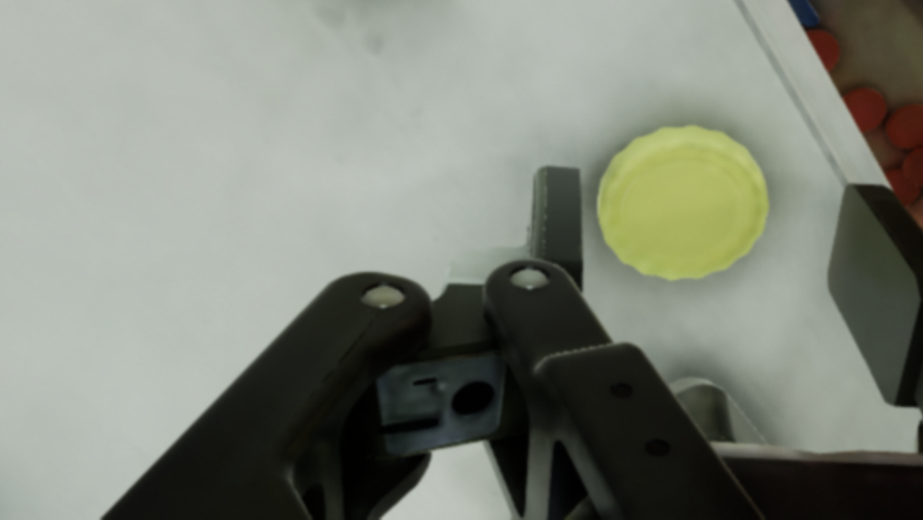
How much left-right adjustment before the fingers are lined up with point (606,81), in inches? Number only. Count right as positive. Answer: -0.7
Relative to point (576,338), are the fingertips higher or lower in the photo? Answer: higher
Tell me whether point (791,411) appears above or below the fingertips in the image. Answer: below
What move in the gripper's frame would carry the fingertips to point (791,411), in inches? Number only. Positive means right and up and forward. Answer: (1.1, -2.3, 0.8)
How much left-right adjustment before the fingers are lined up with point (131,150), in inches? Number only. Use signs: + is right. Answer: -4.2
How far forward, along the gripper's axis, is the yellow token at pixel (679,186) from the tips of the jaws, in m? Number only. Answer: 0.007
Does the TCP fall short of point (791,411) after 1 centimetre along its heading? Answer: yes
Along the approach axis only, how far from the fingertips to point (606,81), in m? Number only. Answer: 0.010
